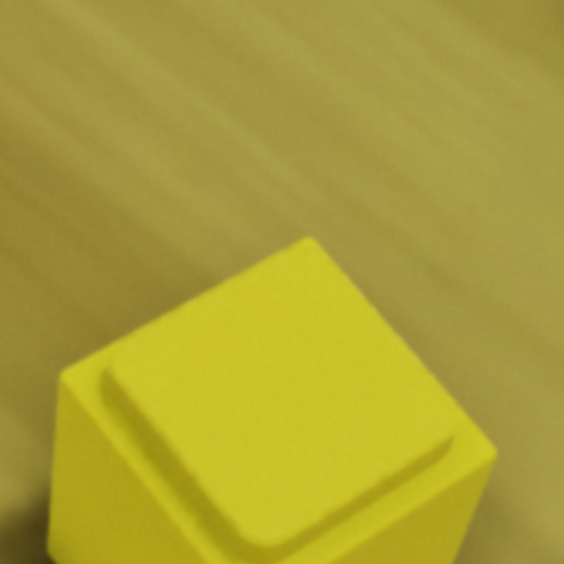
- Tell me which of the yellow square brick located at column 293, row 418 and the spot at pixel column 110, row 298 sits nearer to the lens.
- It looks like the yellow square brick located at column 293, row 418 is nearer.
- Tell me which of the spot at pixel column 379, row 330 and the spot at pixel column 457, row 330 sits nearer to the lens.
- It looks like the spot at pixel column 379, row 330 is nearer.
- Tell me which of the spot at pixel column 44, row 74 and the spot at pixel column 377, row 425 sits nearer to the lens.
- It looks like the spot at pixel column 377, row 425 is nearer.
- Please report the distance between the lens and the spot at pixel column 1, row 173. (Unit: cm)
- Roughly 27.2 cm from the viewpoint.
